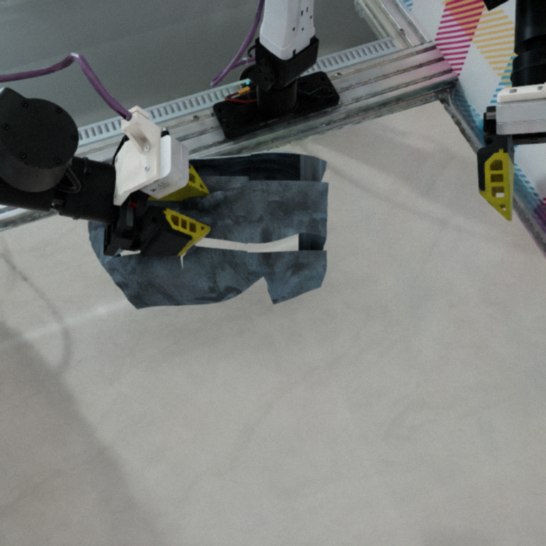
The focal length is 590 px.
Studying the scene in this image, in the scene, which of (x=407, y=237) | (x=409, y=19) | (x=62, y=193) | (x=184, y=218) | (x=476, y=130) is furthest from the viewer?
(x=409, y=19)

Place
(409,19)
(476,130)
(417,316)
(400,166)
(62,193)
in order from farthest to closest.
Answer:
(409,19) > (476,130) > (400,166) > (417,316) > (62,193)

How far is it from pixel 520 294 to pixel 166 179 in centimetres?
54.6

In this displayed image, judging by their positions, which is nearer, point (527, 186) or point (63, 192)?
point (63, 192)

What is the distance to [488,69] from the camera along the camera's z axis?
3.016 ft

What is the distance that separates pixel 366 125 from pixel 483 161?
45.8 cm

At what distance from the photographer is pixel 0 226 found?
2.928 feet

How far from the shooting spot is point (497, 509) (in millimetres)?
684

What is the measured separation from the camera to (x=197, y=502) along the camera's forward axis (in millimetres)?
688

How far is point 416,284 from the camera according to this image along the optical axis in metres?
0.819

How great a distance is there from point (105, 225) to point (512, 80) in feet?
1.323

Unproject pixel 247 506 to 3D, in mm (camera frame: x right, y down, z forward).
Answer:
(-30, 273, 687)

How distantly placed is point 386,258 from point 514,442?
0.953 feet

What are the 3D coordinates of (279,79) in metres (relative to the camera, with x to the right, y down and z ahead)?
(0.009, -0.277, 0.842)

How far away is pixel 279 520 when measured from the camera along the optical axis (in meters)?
0.679

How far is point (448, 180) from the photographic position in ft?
2.954

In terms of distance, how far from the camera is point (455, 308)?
0.802m

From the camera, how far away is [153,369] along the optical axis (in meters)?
0.764

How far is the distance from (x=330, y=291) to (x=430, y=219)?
193mm

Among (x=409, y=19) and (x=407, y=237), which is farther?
(x=409, y=19)

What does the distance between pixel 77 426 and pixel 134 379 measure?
0.088 meters

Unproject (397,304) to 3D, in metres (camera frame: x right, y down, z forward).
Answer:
(0.171, 0.043, 0.805)
